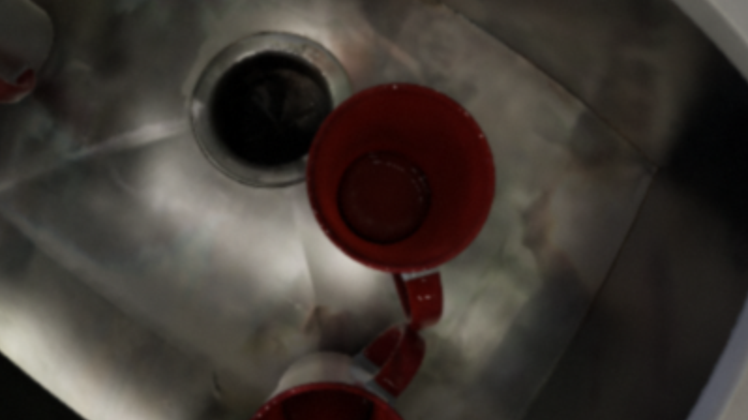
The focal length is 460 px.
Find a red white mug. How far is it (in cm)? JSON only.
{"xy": [364, 188], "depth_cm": 31.2}
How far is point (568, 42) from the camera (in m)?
0.248
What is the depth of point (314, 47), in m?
0.312
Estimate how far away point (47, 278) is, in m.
0.317
